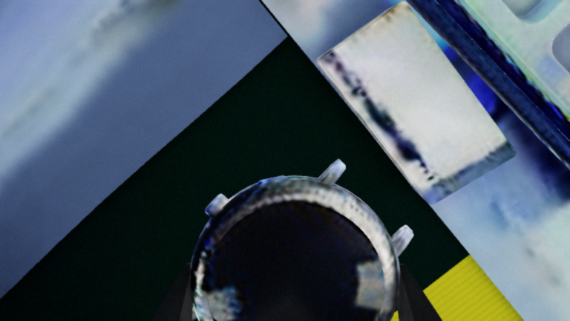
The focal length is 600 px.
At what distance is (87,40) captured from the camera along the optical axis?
0.20m

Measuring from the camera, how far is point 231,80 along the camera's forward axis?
204mm

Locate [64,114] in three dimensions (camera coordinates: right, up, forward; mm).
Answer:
(-76, 16, 206)

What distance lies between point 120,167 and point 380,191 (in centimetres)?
9.2

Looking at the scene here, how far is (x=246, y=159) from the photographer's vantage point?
8.33 inches

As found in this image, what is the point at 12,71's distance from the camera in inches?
8.04

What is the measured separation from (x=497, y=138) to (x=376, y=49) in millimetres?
46

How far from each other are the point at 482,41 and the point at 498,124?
0.03 meters

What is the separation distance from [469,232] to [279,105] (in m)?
0.08

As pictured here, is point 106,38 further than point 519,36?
Yes

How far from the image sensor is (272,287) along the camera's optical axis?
12.6 centimetres

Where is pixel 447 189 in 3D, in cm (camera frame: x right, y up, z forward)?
(5.1, -0.9, 18.7)

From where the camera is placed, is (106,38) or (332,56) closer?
(332,56)

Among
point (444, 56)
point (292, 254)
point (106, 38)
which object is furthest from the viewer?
point (106, 38)

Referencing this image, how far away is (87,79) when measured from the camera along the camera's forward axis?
8.05 inches

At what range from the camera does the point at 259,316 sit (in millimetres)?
127

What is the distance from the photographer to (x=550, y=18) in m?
0.18
